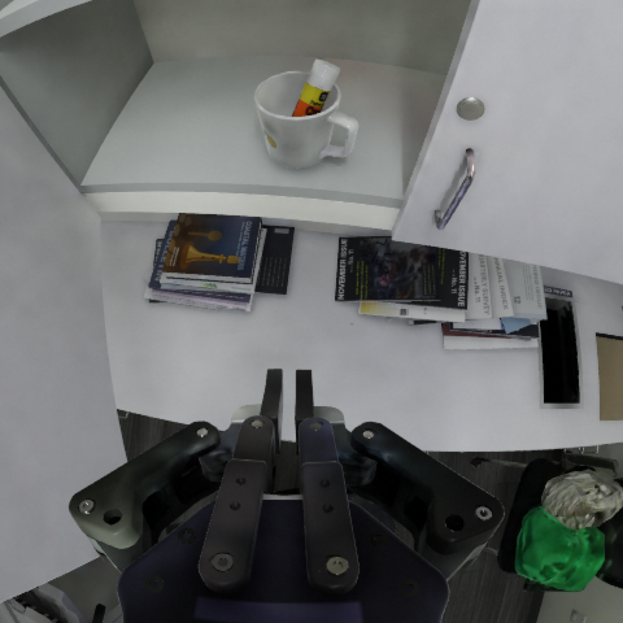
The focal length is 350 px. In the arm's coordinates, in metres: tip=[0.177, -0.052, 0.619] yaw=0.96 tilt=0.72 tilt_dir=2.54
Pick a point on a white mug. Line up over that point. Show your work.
White mug: pixel (314, 136)
Spot straight below the gripper: (302, 422)
Gap right in the picture ≈ 0.019 m
Gap up in the picture ≈ 0.272 m
Picture right, in the arm's axes = (cos(yaw), sin(yaw)) = (cos(0.96), sin(0.96)) = (0.574, 0.819)
Picture up, in the arm's axes = (-sin(yaw), cos(yaw)) = (-0.819, 0.574)
Move = gap right × picture right + gap up × picture up = 0.019 × (0.574, 0.819) + 0.272 × (-0.819, 0.574) = (-0.212, 0.172) m
New position = tip + move = (0.177, -0.052) + (-0.212, 0.172) = (-0.035, 0.120) m
Length of the move = √((-0.212)² + 0.172²) = 0.273 m
Already lined up (within 0.02 m)? 0.273 ≥ 0.02, so no
